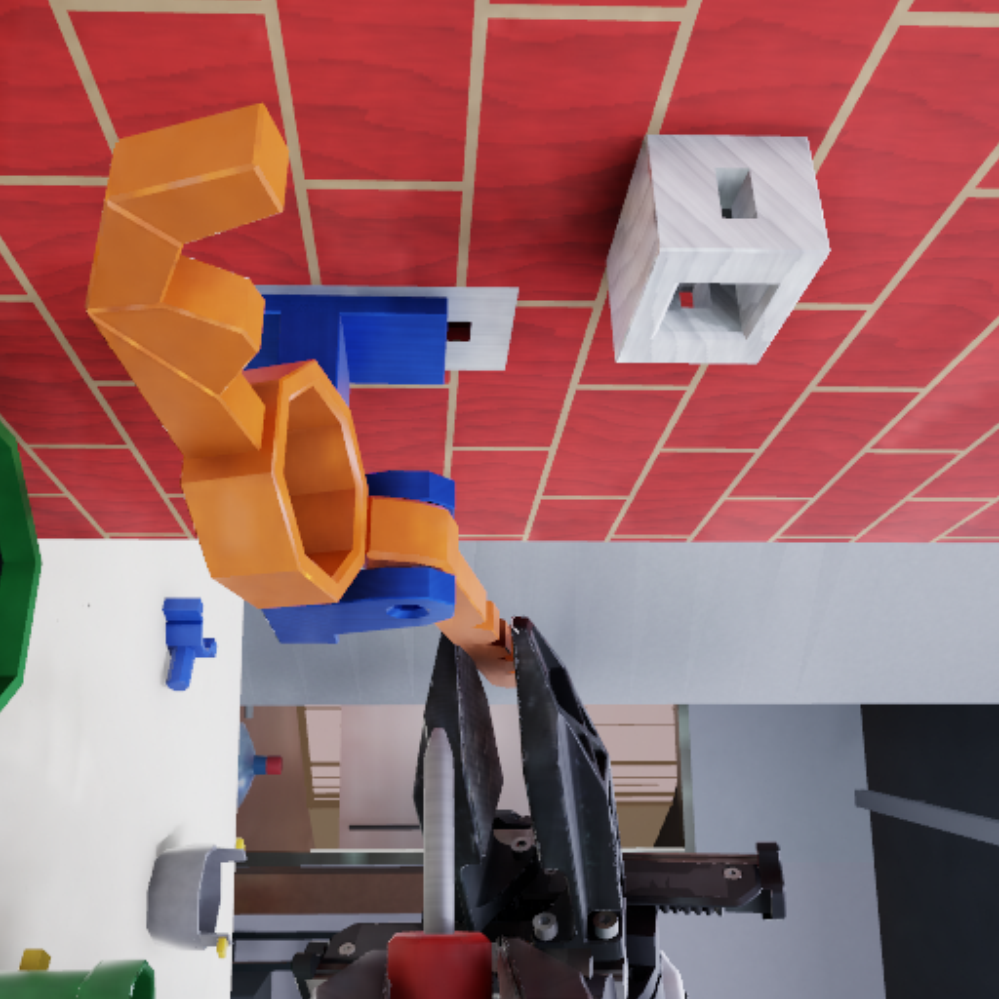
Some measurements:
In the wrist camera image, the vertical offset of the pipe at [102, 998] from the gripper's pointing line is 84 mm down.
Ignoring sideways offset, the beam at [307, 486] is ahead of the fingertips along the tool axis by 19 mm.
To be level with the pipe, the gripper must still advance 109 mm.
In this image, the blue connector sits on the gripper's left.
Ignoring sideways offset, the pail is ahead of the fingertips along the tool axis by 290 mm.
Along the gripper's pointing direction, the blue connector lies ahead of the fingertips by 354 mm.
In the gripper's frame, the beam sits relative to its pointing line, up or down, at 68 mm up.
